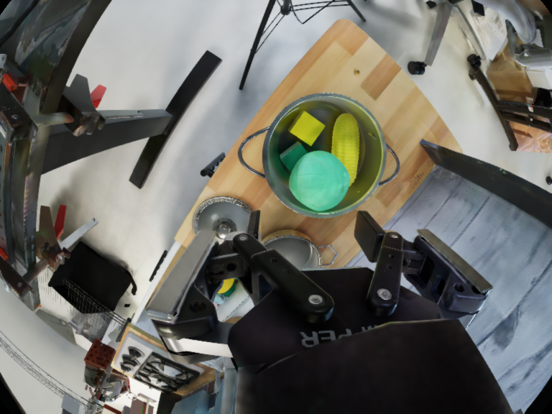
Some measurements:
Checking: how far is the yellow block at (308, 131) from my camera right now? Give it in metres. 0.246 m
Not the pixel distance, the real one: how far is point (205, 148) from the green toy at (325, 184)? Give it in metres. 0.722 m
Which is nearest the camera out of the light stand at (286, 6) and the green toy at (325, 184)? The green toy
